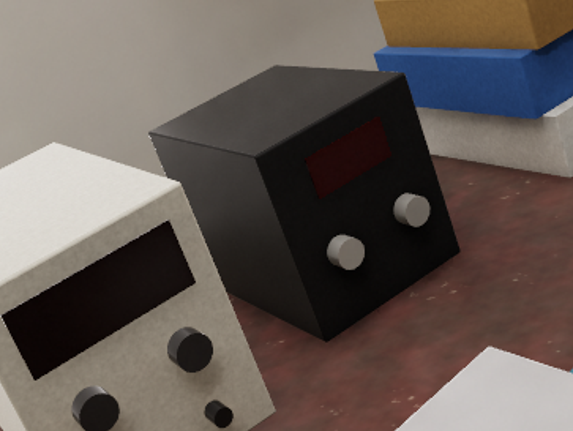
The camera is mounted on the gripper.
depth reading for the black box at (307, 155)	57.7 cm
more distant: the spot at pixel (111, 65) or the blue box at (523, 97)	the spot at pixel (111, 65)
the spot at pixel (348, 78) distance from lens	63.7 cm
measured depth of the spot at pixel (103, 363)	49.5 cm
